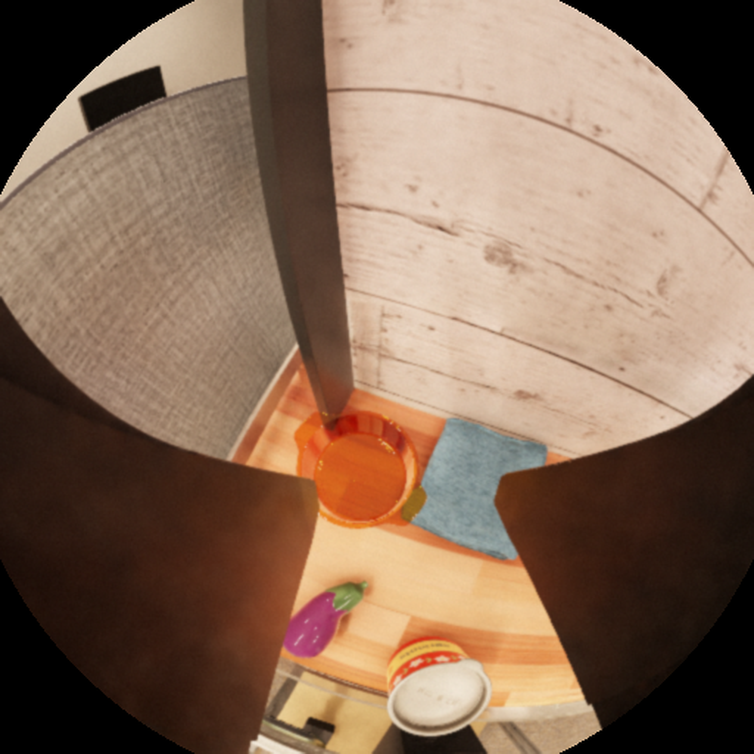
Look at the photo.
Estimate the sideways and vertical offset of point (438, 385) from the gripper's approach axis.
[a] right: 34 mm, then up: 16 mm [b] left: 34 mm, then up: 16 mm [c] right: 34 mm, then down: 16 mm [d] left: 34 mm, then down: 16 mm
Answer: c
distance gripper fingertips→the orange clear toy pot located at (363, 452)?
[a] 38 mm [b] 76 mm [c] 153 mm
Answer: c
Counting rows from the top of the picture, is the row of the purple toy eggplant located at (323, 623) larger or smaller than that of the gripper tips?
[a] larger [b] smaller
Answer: a
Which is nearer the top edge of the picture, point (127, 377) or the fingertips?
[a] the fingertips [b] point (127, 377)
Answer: b
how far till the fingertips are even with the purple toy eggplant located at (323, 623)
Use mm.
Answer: 12 mm
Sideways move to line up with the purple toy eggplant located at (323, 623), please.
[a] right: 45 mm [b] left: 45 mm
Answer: b
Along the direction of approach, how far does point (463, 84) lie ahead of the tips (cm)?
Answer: 1.8 cm
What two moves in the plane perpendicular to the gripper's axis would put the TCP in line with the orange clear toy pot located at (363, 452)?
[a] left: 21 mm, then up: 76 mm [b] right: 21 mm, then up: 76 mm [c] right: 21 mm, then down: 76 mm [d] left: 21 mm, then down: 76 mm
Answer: d
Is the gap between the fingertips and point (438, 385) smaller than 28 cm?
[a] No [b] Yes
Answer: b
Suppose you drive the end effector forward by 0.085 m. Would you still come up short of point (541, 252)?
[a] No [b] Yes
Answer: a
